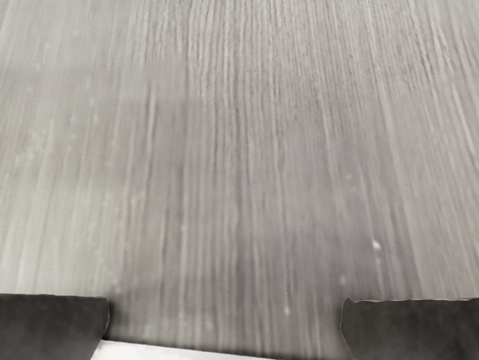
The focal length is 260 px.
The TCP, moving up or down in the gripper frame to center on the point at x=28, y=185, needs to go 31 mm up.
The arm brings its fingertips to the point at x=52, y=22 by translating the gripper 94 mm to the left, 107 mm up and 90 mm forward.
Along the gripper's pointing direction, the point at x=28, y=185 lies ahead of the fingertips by 33 mm.
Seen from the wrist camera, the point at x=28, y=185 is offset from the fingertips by 85 mm to the left.
